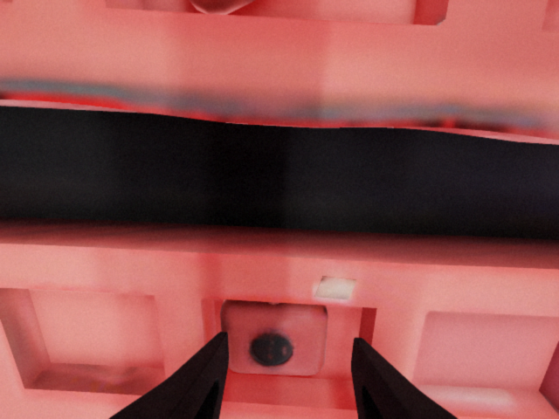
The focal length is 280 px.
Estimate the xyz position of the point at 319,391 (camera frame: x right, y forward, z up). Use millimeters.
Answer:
(17, 116, -76)

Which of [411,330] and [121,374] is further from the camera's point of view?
[121,374]

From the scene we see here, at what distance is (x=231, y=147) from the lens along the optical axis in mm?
105

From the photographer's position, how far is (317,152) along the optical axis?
0.343 ft

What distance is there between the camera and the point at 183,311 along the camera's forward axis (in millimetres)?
99

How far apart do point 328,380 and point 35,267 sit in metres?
0.121

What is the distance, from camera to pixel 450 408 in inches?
4.35

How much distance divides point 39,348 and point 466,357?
0.592ft

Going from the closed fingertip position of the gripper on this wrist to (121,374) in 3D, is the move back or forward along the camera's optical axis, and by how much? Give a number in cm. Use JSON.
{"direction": "forward", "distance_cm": 1.8}

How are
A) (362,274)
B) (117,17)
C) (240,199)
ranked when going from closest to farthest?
(117,17), (362,274), (240,199)

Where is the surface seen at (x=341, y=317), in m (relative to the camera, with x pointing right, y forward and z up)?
(0.025, 0.111, -0.043)

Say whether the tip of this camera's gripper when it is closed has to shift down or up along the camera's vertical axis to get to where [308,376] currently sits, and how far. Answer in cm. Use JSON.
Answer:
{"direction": "down", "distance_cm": 2.1}

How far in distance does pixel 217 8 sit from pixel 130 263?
0.261 feet

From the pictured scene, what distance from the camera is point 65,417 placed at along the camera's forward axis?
0.118 m

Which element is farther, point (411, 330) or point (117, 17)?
point (411, 330)

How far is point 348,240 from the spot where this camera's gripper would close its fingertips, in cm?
4.6

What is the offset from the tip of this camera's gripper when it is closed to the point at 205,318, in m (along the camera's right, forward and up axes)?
(-0.031, 0.000, 0.011)

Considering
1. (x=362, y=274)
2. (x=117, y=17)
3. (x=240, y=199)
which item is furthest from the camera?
(x=240, y=199)

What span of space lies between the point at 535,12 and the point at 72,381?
18.3 centimetres

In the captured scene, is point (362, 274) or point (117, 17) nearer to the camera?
point (117, 17)

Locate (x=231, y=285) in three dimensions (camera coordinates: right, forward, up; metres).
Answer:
(-0.017, 0.094, -0.026)

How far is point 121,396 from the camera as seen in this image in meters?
0.113

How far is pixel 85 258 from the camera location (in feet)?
0.309

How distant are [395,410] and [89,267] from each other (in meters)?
0.100

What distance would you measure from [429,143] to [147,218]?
0.115 meters

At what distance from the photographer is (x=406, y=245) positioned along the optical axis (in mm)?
101

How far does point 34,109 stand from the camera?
104mm
